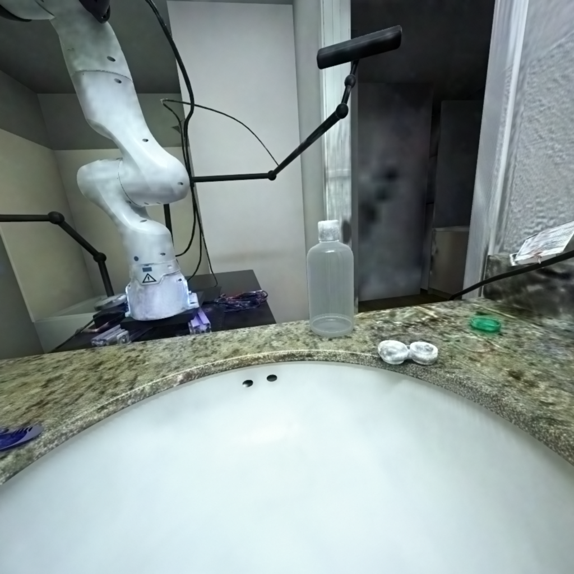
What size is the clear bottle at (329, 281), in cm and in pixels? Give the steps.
Actual span ≈ 13.5 cm
Edge pixels: (329, 239), (330, 336)
Apparent span = √((330 - 329)² + (336 - 239)²) = 97 px
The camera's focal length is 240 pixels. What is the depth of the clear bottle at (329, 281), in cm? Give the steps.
Distance from the camera = focal length × actual span / apparent span = 240 × 13.5 / 97 = 33.4 cm
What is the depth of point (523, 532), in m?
0.183
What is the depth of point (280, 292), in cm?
204.7
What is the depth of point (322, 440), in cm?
29.1
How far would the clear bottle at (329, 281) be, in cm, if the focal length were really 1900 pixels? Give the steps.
Distance from the camera = focal length × actual span / apparent span = 1900 × 13.5 / 97 = 264.4 cm
